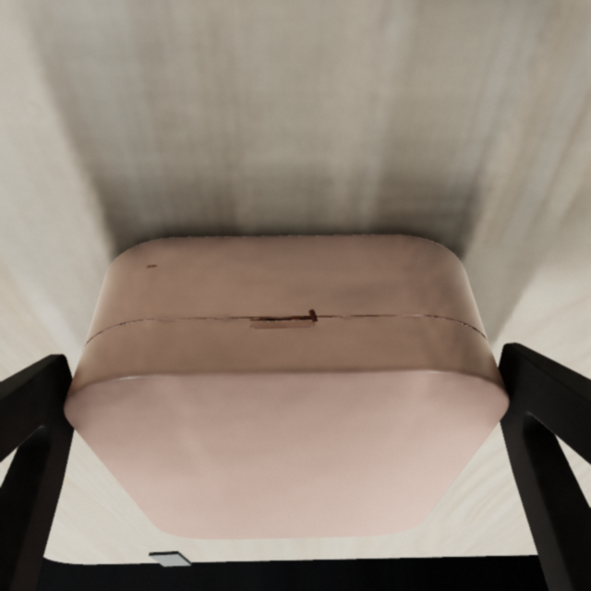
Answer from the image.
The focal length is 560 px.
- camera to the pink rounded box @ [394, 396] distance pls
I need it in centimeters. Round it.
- 10 cm.
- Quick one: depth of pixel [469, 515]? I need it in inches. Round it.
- 12 in.
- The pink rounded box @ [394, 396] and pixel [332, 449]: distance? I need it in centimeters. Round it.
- 3 cm.
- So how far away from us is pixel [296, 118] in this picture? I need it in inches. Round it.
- 4 in.
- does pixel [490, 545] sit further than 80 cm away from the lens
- No.
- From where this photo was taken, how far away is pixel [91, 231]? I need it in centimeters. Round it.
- 12 cm.
